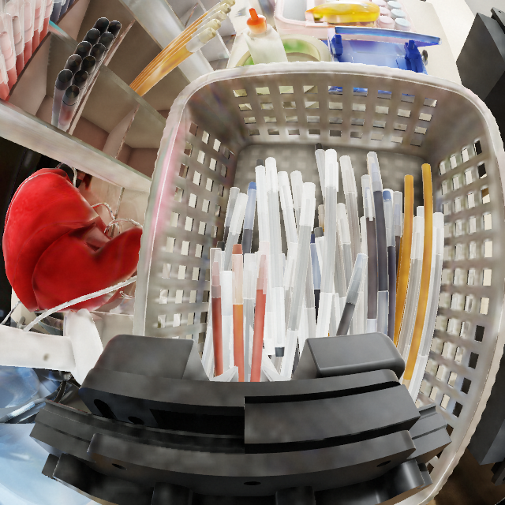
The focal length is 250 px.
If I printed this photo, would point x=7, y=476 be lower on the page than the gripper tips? Yes
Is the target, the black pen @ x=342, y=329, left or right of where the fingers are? Right
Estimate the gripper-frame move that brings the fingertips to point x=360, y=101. 7.5 cm right, then 16.6 cm up, then 6.0 cm forward
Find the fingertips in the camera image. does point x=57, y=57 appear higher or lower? Higher
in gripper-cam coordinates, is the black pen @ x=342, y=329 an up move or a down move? Up
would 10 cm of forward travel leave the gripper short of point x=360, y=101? No
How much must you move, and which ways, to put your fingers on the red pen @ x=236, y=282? 0.8 cm left, then 4.5 cm up, then 3.7 cm forward
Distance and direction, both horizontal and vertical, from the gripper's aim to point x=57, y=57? 11.6 cm left, then 20.2 cm up
